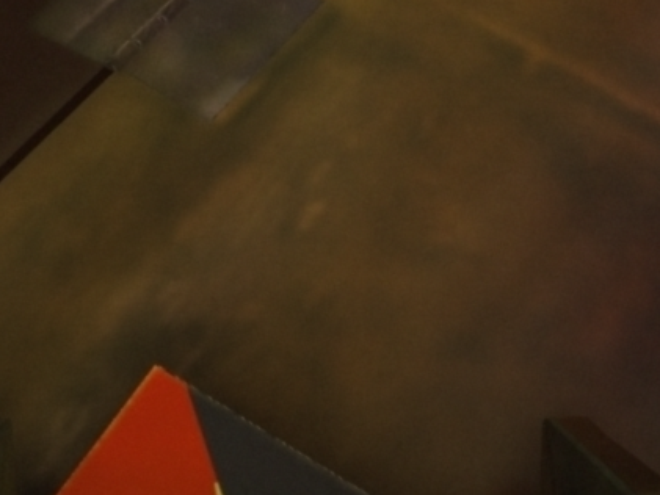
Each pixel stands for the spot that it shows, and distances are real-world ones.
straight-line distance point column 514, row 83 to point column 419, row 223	43 millimetres.
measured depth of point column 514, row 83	203 millimetres.
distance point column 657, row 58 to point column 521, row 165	45 millimetres.
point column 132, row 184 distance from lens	186 millimetres.
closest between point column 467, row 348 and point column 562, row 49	Point column 467, row 348.
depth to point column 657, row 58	208 millimetres.
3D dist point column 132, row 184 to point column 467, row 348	77 millimetres.
